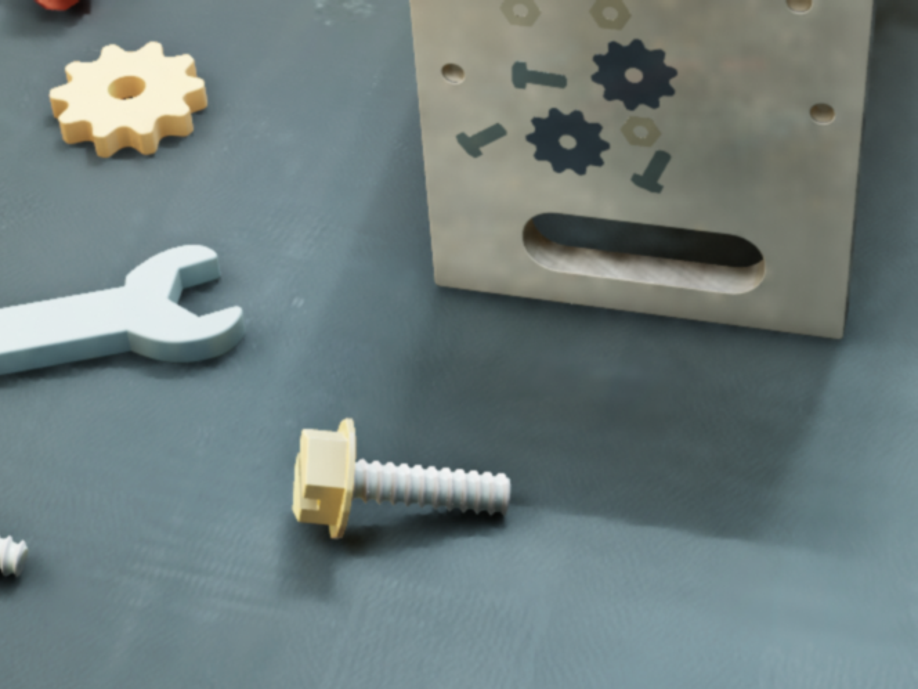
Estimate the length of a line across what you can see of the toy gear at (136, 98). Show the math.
True size ≈ 5.4 cm
Edges: (51, 105), (205, 94)
Apparent size = √((205 − 51)² + (105 − 94)²) = 154 px
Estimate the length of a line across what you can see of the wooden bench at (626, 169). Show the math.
True size ≈ 12.9 cm
Edges: (424, 169), (861, 169)
Apparent size = 861 − 424 = 437 px
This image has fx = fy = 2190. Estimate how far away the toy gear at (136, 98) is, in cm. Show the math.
Distance = focal length × true size / apparent size = 2190 × 5.4 / 154 = 76.8 cm
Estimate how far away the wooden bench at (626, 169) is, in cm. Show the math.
Distance = focal length × true size / apparent size = 2190 × 12.9 / 437 = 64.6 cm
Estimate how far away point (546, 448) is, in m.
0.638
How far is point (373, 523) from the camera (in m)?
0.623
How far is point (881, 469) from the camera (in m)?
0.623
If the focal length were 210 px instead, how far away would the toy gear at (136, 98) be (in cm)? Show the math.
Distance = focal length × true size / apparent size = 210 × 5.4 / 154 = 7.4 cm
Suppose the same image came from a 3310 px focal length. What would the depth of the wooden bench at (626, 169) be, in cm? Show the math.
Distance = focal length × true size / apparent size = 3310 × 12.9 / 437 = 97.7 cm
